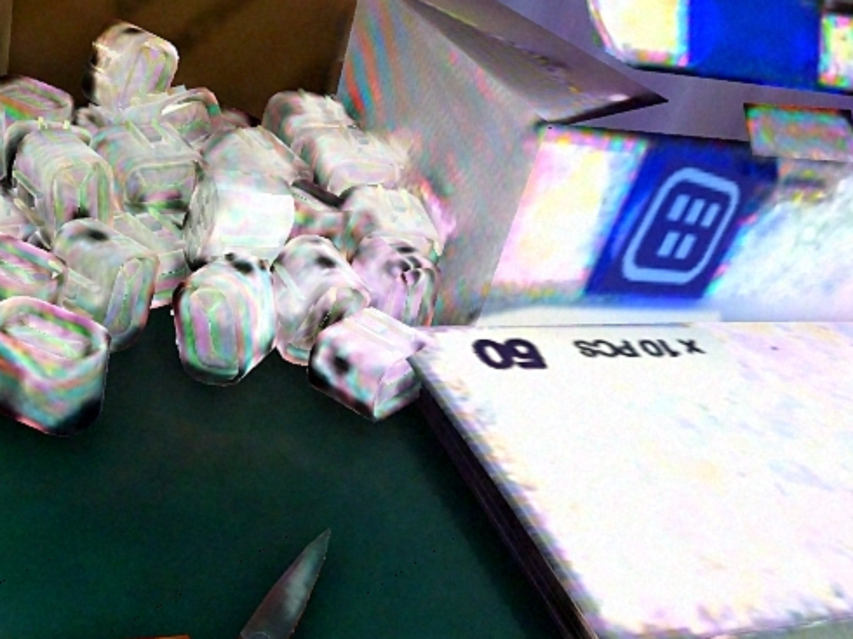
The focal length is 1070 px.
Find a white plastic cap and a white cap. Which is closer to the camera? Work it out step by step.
White plastic cap: pixel (42, 349), depth ~ 25.0 cm
White cap: pixel (371, 218), depth ~ 31.3 cm
Compare the depths: 25.0 < 31.3
Closer to the camera: white plastic cap
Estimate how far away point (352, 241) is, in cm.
31.4
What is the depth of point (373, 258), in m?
0.310
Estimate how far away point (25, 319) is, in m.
0.258
